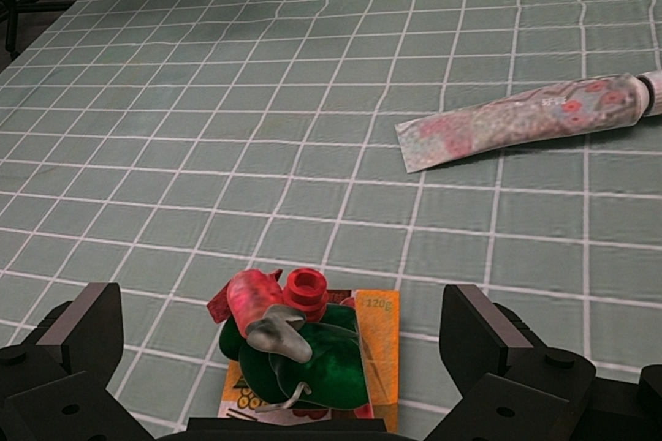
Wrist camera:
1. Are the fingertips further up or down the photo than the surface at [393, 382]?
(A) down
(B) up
(B)
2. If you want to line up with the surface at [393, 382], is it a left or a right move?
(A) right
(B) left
(A)
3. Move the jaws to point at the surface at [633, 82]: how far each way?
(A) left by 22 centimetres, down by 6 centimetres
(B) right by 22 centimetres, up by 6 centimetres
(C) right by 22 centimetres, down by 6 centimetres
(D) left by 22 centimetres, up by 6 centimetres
(B)
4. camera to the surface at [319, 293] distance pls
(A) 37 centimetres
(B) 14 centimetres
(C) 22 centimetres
(C)
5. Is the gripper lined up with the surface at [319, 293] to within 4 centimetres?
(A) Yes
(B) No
(A)
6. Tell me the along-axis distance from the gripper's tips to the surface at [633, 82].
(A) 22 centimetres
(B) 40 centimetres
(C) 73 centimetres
(A)
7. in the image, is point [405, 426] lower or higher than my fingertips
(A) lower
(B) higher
(A)
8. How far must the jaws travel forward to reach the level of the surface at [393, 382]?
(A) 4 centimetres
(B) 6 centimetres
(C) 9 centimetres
(C)
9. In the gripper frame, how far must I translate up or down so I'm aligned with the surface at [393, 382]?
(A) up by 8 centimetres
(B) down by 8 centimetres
(B)
